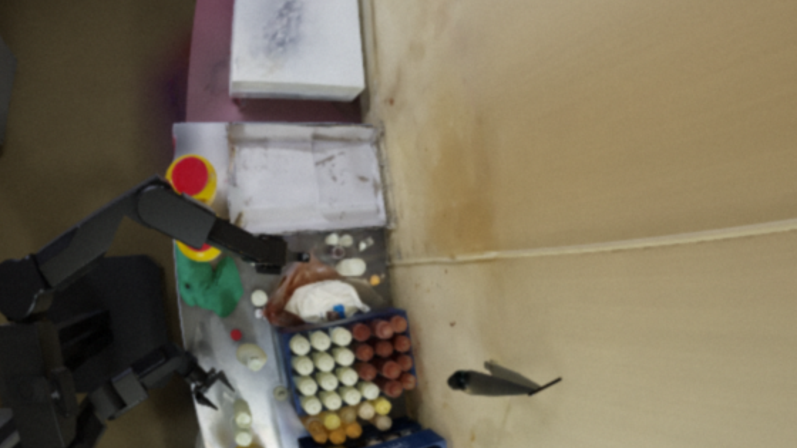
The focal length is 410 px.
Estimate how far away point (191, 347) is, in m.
1.146
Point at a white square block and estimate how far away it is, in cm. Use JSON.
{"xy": [295, 51], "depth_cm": 139.2}
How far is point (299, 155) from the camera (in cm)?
139.6
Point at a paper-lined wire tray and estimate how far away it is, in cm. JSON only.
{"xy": [305, 188], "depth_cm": 139.0}
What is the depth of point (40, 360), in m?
0.511
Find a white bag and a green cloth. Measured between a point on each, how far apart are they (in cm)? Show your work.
White bag: pixel (338, 305), depth ≈ 132.9 cm
Green cloth: pixel (218, 290), depth ≈ 119.4 cm
Difference across the image ≈ 38.0 cm
Depth difference = 132.9 − 119.4 = 13.5 cm
Distance = √(difference across the image² + depth difference²) = √(38.0² + 13.5²) = 40.3 cm
